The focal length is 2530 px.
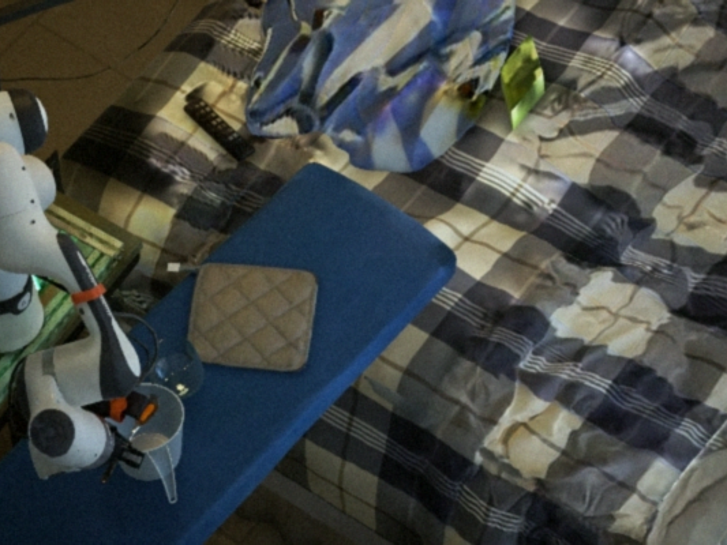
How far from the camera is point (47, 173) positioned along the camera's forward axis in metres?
4.130

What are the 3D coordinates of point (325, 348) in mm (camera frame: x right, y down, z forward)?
(-66, 130, 4332)

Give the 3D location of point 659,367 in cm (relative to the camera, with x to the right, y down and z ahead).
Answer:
(53.2, 17.0, 453.6)

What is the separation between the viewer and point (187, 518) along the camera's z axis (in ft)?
13.588

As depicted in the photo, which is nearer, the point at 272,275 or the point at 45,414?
the point at 45,414

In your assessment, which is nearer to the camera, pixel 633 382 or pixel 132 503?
pixel 132 503

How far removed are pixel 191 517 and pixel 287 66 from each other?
107.2 centimetres

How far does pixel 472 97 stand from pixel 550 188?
231mm

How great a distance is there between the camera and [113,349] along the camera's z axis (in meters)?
3.732

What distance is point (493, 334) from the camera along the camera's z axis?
4539 millimetres

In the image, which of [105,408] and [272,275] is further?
[272,275]

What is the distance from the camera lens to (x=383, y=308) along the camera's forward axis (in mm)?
4381

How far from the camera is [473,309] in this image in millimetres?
4568

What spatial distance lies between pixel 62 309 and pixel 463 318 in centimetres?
72.1

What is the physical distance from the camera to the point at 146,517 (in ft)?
13.588

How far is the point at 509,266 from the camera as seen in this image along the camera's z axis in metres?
4.635

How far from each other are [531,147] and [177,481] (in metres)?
1.015
